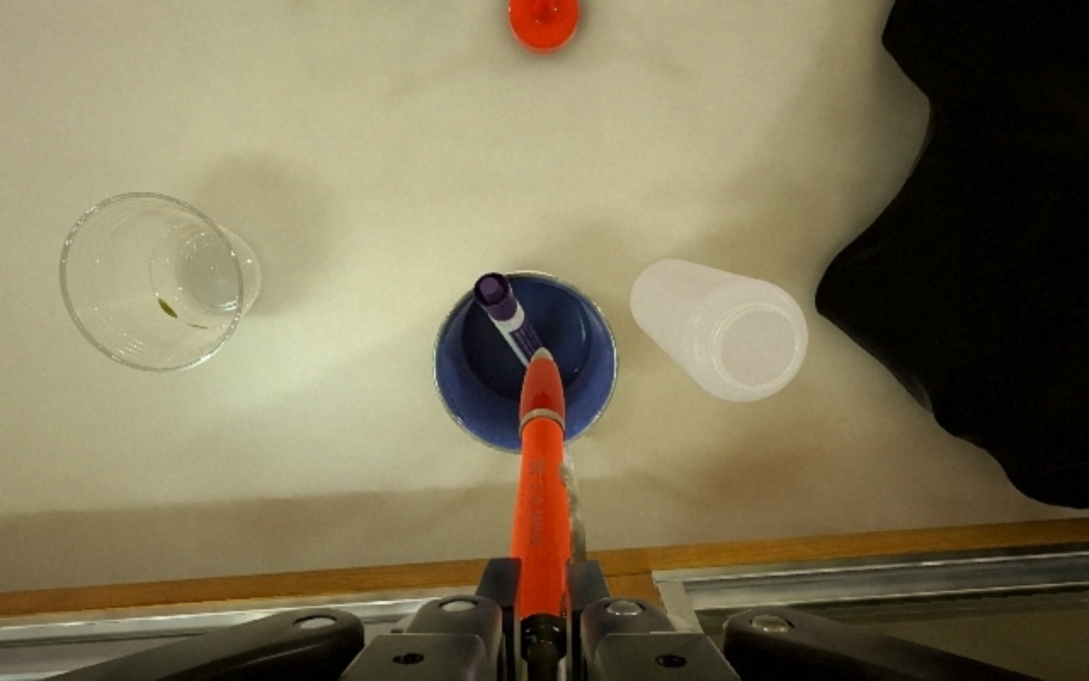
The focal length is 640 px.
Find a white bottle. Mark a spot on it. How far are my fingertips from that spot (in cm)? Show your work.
Where the fingertips would meet: pixel (542, 607), depth ≈ 13.1 cm
White bottle: pixel (705, 314), depth ≈ 26.2 cm
Forward = object depth − fingertip depth = 26.2 − 13.1 = 13.1 cm
Right of the fingertips ≈ 6.7 cm
Down from the fingertips ≈ -6.6 cm
Total distance = √(forward² + right² + down²) = √(13.1² + 6.7² + (-6.6)²) = 16.1 cm
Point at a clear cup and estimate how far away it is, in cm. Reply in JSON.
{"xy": [114, 271], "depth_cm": 36.3}
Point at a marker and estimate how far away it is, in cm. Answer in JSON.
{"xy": [530, 344], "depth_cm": 36.4}
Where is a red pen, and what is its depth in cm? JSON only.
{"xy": [543, 506], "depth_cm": 14.3}
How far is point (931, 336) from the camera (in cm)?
36.6
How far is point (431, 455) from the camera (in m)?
0.434
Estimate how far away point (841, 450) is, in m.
0.439
